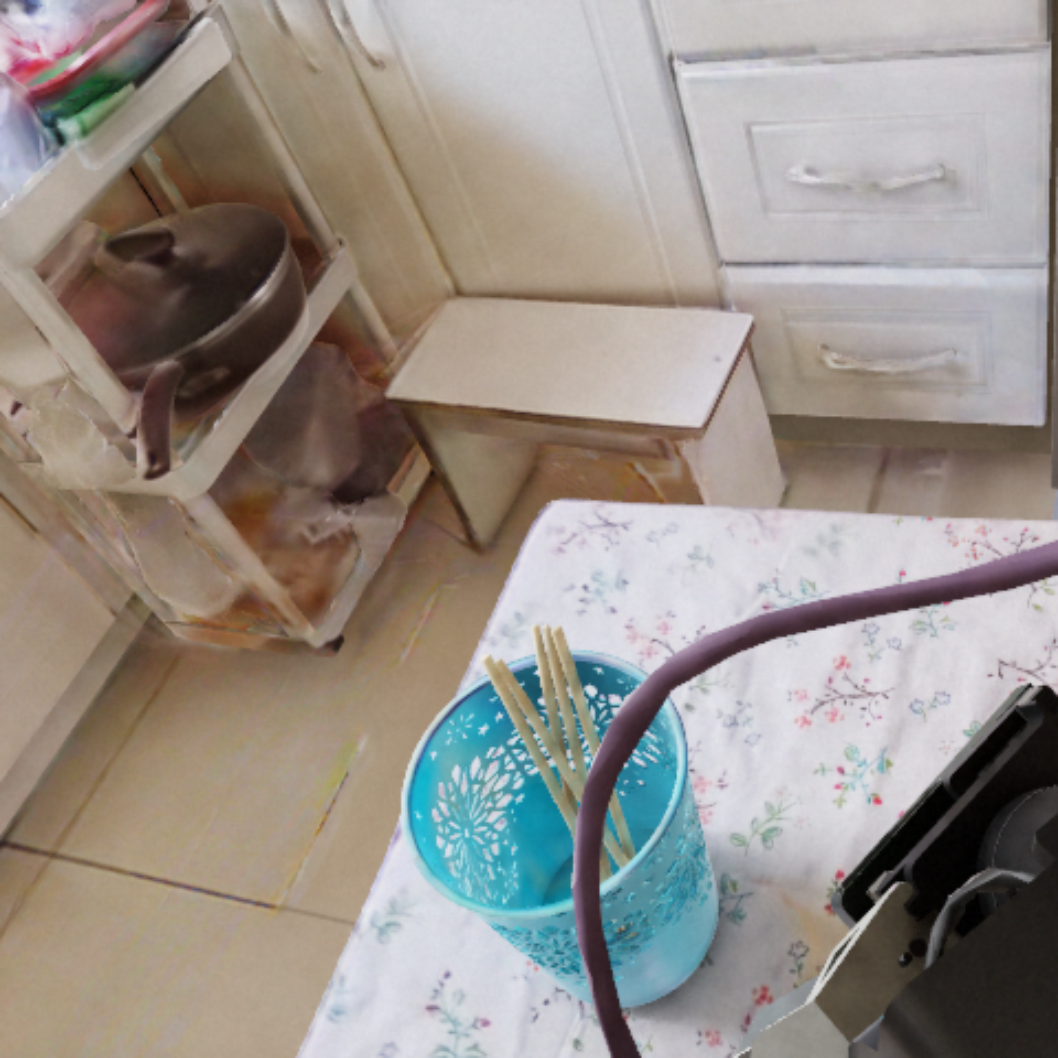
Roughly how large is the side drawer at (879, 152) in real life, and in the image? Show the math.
Physical size ≈ 31.1 cm
Opposite edges: (698, 152), (1049, 152)
Apparent size = 1049 - 698 = 351 px
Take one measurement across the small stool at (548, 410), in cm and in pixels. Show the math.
Physical size ≈ 38.1 cm
Opposite edges: (412, 430), (760, 380)
Apparent size = √((760 - 412)² + (430 - 380)²) = 352 px
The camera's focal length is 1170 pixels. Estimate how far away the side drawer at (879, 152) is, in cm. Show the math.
Distance from the camera = focal length × physical size / apparent size = 1170 × 31.1 / 351 = 103.7 cm
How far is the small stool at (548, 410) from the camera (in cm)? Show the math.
Distance from the camera = focal length × physical size / apparent size = 1170 × 38.1 / 352 = 126.6 cm
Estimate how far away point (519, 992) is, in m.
0.61
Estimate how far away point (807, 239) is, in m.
1.13
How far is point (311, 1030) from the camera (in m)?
0.62
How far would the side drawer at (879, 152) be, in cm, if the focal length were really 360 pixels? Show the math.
Distance from the camera = focal length × physical size / apparent size = 360 × 31.1 / 351 = 31.9 cm
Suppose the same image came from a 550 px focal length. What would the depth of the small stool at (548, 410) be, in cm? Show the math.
Distance from the camera = focal length × physical size / apparent size = 550 × 38.1 / 352 = 59.5 cm
